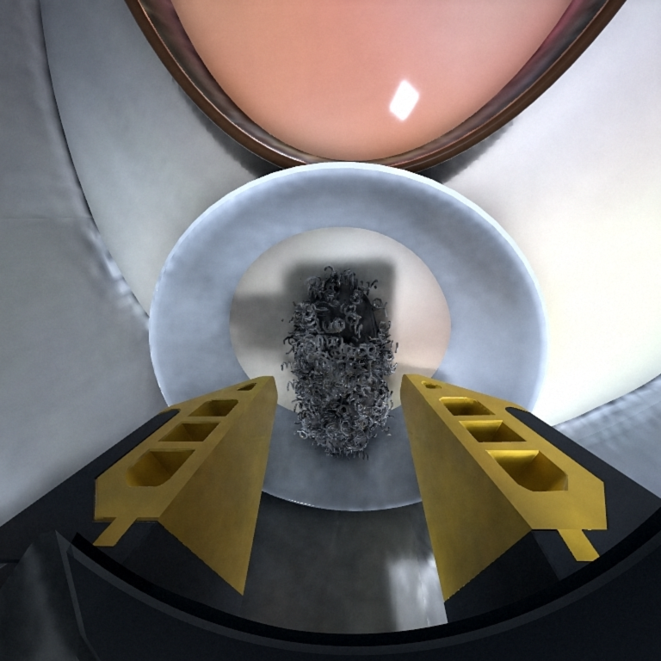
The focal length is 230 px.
Prompt: Not the pixel distance, the real one: how far is the pale blue-grey bowl at (x=479, y=269) from the surface at (x=515, y=546)?
Options: 2.8 in | 4.6 in | 7.7 in | 12.8 in
Response: 2.8 in

Prompt: How far is the grey steel wool scrubber at (x=337, y=385) from me, looking through this camera?
Options: 4.0 in | 2.6 in | 6.0 in | 9.1 in
Response: 4.0 in

Prompt: In the actual world, the grey steel wool scrubber at (x=337, y=385) is how far from the surface at (x=157, y=344)?
Options: 2.8 in | 1.5 in | 0.8 in
Response: 2.8 in

Prompt: Quick one: depth of the surface at (x=157, y=344)?
Options: 3.4 in | 6.1 in
Response: 3.4 in

Prompt: Which is at less depth: the surface at (x=515, y=546) or the surface at (x=415, y=417)?
Options: the surface at (x=515, y=546) | the surface at (x=415, y=417)
Response: the surface at (x=515, y=546)

